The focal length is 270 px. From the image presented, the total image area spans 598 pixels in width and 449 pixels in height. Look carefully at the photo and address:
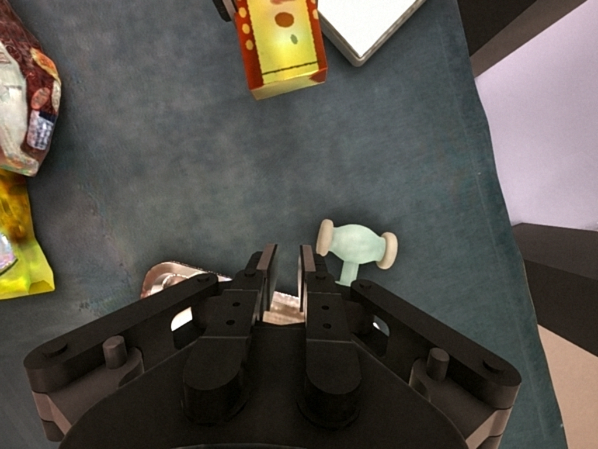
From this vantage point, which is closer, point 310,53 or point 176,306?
point 176,306

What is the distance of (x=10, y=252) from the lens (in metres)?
0.247

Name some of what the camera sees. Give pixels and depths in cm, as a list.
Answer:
- light green mallet (361, 248): 23.2 cm

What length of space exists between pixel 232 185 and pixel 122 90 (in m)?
0.139

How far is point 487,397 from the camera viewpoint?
68 millimetres

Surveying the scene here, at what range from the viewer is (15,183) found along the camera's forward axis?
0.868 feet

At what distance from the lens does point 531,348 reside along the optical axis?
0.276 m

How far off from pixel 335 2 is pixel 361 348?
0.274 m

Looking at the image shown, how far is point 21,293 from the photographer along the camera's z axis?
262 millimetres

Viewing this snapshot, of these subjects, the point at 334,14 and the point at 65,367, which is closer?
the point at 65,367

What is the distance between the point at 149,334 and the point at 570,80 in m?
0.924

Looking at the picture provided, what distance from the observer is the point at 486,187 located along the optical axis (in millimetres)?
260

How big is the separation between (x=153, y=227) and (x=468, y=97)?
333mm

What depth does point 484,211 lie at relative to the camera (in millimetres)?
263

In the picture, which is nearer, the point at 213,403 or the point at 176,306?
the point at 213,403

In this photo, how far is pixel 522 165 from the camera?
0.630 m

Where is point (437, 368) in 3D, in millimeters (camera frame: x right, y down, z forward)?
(38, 40, 74)

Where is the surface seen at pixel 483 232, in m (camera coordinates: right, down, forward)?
(0.184, 0.008, 0.265)
